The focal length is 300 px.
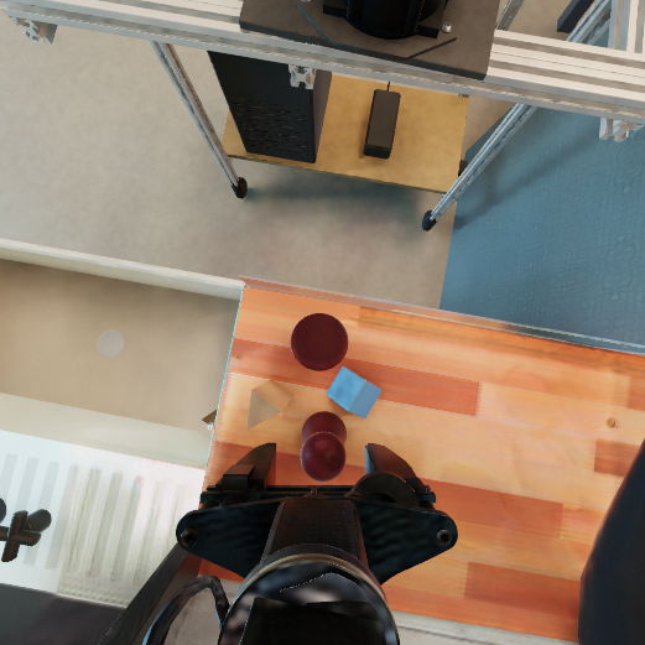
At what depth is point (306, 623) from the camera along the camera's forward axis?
0.061 metres

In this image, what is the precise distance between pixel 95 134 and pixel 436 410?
44.98 inches

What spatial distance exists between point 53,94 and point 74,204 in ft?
1.129

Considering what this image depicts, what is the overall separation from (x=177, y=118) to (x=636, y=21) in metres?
0.981

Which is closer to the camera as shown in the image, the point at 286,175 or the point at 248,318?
the point at 248,318

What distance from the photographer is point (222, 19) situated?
0.779ft

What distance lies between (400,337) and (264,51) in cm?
26.3

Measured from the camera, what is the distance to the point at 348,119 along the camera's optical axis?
68.3 centimetres

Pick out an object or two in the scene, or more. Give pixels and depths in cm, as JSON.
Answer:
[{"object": "blue block", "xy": [343, 389], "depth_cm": 25.4}, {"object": "elongated wooden block", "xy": [276, 400], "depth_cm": 20.7}, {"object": "dark red cylinder", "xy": [328, 346], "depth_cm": 20.9}]

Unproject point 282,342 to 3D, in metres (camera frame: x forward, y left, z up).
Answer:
(0.269, 0.035, -0.018)

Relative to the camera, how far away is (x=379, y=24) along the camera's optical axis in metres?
0.212

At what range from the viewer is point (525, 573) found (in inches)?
9.83

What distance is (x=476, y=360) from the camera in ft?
0.874

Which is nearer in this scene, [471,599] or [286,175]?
[471,599]

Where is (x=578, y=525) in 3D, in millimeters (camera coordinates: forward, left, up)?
(253, -220, -174)

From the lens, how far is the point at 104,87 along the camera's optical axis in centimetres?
88.0

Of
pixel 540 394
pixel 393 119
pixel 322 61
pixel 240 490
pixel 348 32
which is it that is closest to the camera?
pixel 240 490

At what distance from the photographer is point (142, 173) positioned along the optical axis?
0.855 meters
